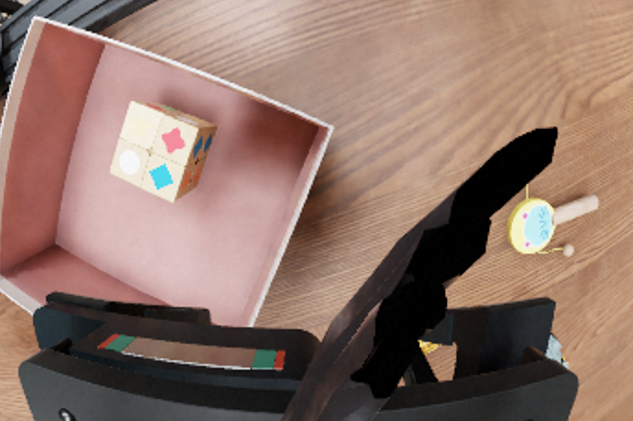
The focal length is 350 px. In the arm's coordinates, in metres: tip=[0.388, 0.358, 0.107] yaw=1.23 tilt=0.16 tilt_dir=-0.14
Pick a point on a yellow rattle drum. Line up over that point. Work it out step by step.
Yellow rattle drum: at (532, 225)
Spot straight below the gripper: (301, 236)
Error right in the picture ≈ 0.198 m
Error up in the picture ≈ 0.003 m
Picture right, in the arm's axes = (cos(yaw), sin(yaw)) = (cos(1.23), sin(1.23)) = (0.334, 0.942)
Picture up, in the arm's axes = (-sin(yaw), cos(yaw)) = (-0.942, 0.334)
Move = error right × picture right + error up × picture up = 0.198 × (0.334, 0.942) + 0.003 × (-0.942, 0.334) = (0.063, 0.188) m
New position = tip + move = (0.388, 0.358) + (0.063, 0.188) = (0.451, 0.546) m
Length of the move = √(0.063² + 0.188²) = 0.198 m
Lined up before moving (within 0.02 m)? 0.198 ≥ 0.02, so no
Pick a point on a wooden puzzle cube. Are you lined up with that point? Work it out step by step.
Wooden puzzle cube: at (157, 166)
Spot straight below the gripper: (301, 236)
Error right in the picture ≈ -0.088 m
Error up in the picture ≈ 0.061 m
Picture right, in the arm's axes = (cos(yaw), sin(yaw)) = (cos(1.23), sin(1.23)) = (0.334, 0.942)
Picture up, in the arm's axes = (-sin(yaw), cos(yaw)) = (-0.942, 0.334)
Move = error right × picture right + error up × picture up = -0.088 × (0.334, 0.942) + 0.061 × (-0.942, 0.334) = (-0.087, -0.063) m
New position = tip + move = (0.388, 0.358) + (-0.087, -0.063) = (0.301, 0.295) m
Length of the move = √((-0.087)² + (-0.063)²) = 0.107 m
Lined up (within 0.02 m)? 0.107 ≥ 0.02, so no
